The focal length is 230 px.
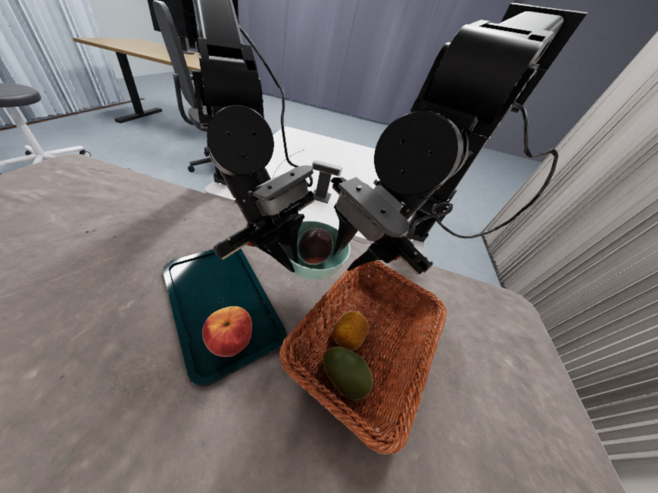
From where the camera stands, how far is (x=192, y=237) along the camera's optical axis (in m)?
0.533

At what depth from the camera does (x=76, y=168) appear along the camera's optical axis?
0.619 m

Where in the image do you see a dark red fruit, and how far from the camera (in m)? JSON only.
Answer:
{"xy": [319, 250], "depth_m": 0.396}

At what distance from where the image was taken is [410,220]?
0.688 m

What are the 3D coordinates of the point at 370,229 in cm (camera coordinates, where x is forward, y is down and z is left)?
(23.2, -1.6, -3.7)

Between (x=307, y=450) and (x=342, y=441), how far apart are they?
50mm

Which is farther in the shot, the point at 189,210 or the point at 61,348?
the point at 189,210

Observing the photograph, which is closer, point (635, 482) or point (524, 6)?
point (524, 6)

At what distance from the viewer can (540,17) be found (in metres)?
0.301

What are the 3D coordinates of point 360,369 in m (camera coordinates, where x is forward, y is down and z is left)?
(0.349, 0.182, -0.041)

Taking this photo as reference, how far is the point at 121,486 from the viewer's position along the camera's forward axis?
9.59 inches

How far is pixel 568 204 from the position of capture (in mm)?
1521

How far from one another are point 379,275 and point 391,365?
0.571ft

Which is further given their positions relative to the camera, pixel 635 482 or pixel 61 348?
pixel 635 482

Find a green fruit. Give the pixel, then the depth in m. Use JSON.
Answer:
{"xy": [345, 367], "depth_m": 0.348}

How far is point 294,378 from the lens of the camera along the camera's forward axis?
12.38 inches

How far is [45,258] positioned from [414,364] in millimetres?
716

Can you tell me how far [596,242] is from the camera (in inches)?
50.27

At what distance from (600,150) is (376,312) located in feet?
5.906

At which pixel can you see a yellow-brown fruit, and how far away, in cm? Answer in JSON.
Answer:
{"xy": [351, 333], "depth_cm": 39.5}
